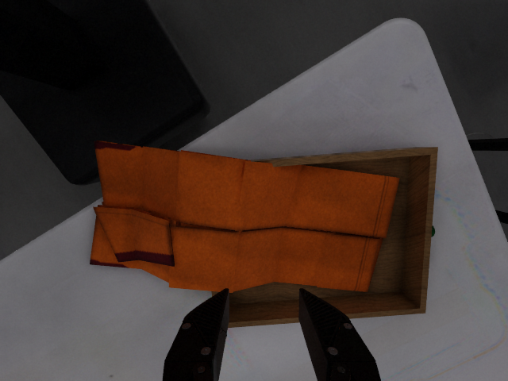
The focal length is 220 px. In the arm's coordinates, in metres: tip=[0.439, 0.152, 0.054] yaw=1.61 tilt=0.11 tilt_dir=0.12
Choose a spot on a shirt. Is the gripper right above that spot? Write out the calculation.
Shirt: at (258, 204)
Spot straight below the gripper: (259, 247)
Offset right in the picture ≈ -0.002 m
Offset up in the picture ≈ 0.059 m
Picture right, in the arm's axes = (cos(yaw), sin(yaw)) = (cos(1.61), sin(1.61)) = (-0.039, 0.999)
Picture up, in the arm's axes = (-sin(yaw), cos(yaw)) = (-0.999, -0.039)
Move = offset right × picture right + offset up × picture up = -0.002 × (-0.039, 0.999) + 0.059 × (-0.999, -0.039) = (-0.059, -0.004) m
New position = tip + move = (0.439, 0.152) + (-0.059, -0.004) = (0.380, 0.148) m
Distance to move = √((-0.059)² + (-0.004)²) = 0.059 m
Lined up (within 0.02 m)? 0.059 ≥ 0.02, so no
